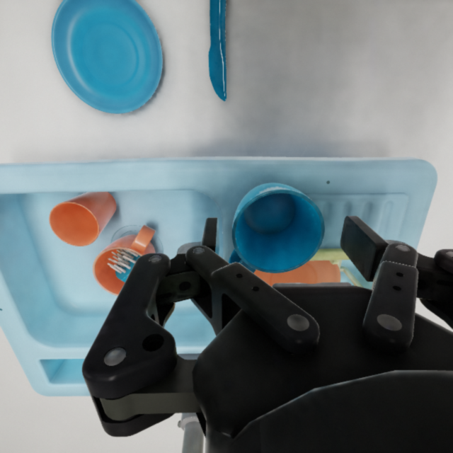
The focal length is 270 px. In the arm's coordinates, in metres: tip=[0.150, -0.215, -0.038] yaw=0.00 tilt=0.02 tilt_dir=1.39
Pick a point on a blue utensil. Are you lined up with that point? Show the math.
Blue utensil: at (215, 58)
Where the gripper would land: (269, 205)
Gap right in the image: about -0.041 m
Gap up in the image: about 0.111 m
Image right, in the arm's axes = (cos(yaw), sin(yaw)) = (cos(0.00), sin(0.00)) = (1.000, 0.000)
Image up, in the arm's axes = (-sin(yaw), cos(yaw)) = (0.000, 1.000)
Move = gap right * image right + gap up * image up = -0.041 * (1.000, 0.000) + 0.111 * (0.000, 1.000) = (-0.041, 0.111) m
Goal = tip + move = (0.150, -0.215) + (-0.041, 0.111) = (0.109, -0.104) m
Distance to move = sqrt((-0.041)^2 + 0.111^2) = 0.118 m
Lined up (within 0.02 m)? 0.118 >= 0.02, so no
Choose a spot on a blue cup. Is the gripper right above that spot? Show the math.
Blue cup: at (287, 232)
Where the gripper would land: (269, 205)
Gap right in the image: about 0.014 m
Gap up in the image: about -0.020 m
Image right, in the arm's axes = (cos(yaw), sin(yaw)) = (cos(0.00), sin(0.00)) = (1.000, 0.000)
Image up, in the arm's axes = (-sin(yaw), cos(yaw)) = (0.000, 1.000)
Move = gap right * image right + gap up * image up = 0.014 * (1.000, 0.000) + (-0.020) * (0.000, 1.000) = (0.014, -0.020) m
Goal = tip + move = (0.150, -0.215) + (0.014, -0.020) = (0.164, -0.235) m
Distance to move = sqrt(0.014^2 + (-0.020)^2) = 0.024 m
Lined up (within 0.02 m)? 0.024 >= 0.02, so no
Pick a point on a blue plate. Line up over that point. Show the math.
Blue plate: at (124, 48)
Where the gripper would land: (269, 205)
Gap right in the image: about -0.123 m
Gap up in the image: about 0.120 m
Image right, in the arm's axes = (cos(yaw), sin(yaw)) = (cos(0.00), sin(0.00)) = (1.000, 0.000)
Image up, in the arm's axes = (-sin(yaw), cos(yaw)) = (0.000, 1.000)
Move = gap right * image right + gap up * image up = -0.123 * (1.000, 0.000) + 0.120 * (0.000, 1.000) = (-0.123, 0.120) m
Goal = tip + move = (0.150, -0.215) + (-0.123, 0.120) = (0.027, -0.095) m
Distance to move = sqrt((-0.123)^2 + 0.120^2) = 0.172 m
Lined up before the move (within 0.02 m)? 0.172 >= 0.02, so no
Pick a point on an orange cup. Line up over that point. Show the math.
Orange cup: at (83, 213)
Where the gripper would land: (269, 205)
Gap right in the image: about -0.175 m
Gap up in the image: about -0.024 m
Image right, in the arm's axes = (cos(yaw), sin(yaw)) = (cos(0.00), sin(0.00)) = (1.000, 0.000)
Image up, in the arm's axes = (-sin(yaw), cos(yaw)) = (0.000, 1.000)
Move = gap right * image right + gap up * image up = -0.175 * (1.000, 0.000) + (-0.024) * (0.000, 1.000) = (-0.175, -0.024) m
Goal = tip + move = (0.150, -0.215) + (-0.175, -0.024) = (-0.025, -0.239) m
Distance to move = sqrt((-0.175)^2 + (-0.024)^2) = 0.177 m
Lined up before the move (within 0.02 m)? 0.177 >= 0.02, so no
